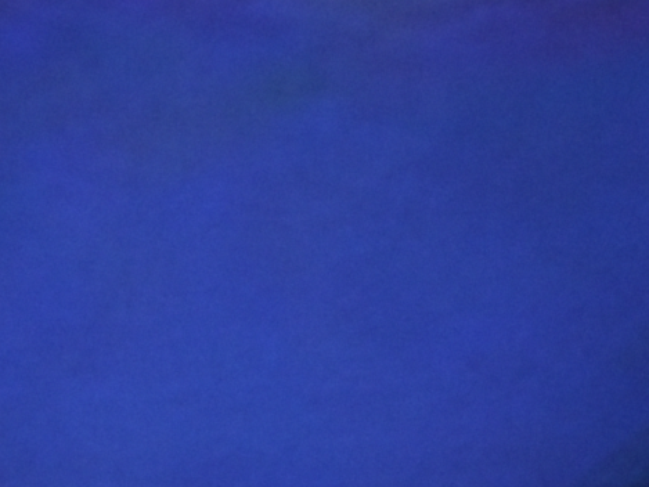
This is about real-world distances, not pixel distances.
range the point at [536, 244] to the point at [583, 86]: 12 millimetres.
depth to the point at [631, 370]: 92 millimetres.
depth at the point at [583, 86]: 74 millimetres.
